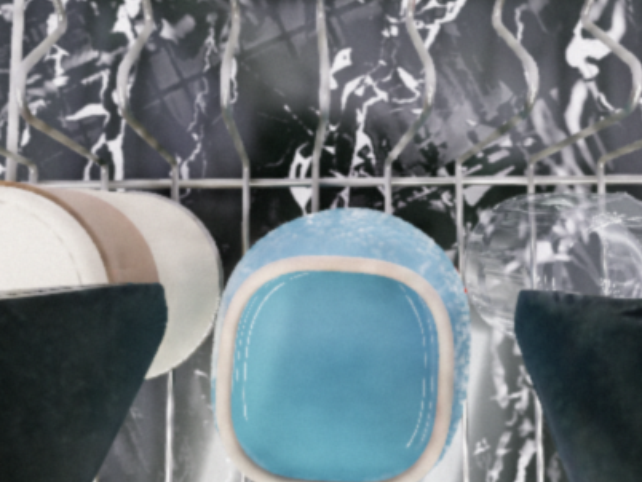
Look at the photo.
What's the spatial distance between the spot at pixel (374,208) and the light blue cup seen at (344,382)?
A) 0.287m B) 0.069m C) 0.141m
C
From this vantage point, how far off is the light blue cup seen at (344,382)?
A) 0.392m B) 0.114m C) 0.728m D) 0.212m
B
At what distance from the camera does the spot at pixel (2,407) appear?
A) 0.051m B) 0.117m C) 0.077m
C
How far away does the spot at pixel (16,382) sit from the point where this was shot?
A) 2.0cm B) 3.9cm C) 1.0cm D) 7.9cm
D
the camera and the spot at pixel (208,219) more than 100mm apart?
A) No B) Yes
B
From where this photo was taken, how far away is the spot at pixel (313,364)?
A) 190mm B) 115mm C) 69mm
B
